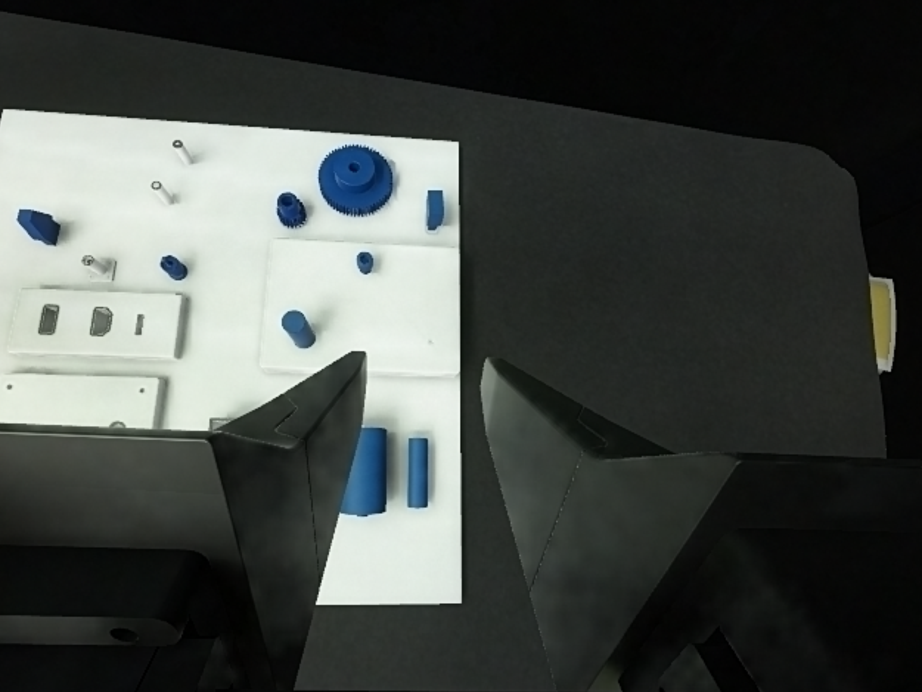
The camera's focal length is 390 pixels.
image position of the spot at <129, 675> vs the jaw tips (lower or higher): lower
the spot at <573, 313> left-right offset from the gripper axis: right 137 mm
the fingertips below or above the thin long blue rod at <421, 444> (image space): above
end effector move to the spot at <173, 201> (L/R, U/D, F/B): left 196 mm, then up 17 mm, then forward 260 mm
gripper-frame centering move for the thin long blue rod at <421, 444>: right 4 mm, then down 131 mm
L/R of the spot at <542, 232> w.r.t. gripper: right
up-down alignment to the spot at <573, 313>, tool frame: down 67 mm
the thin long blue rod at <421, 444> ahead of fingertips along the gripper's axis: 125 mm
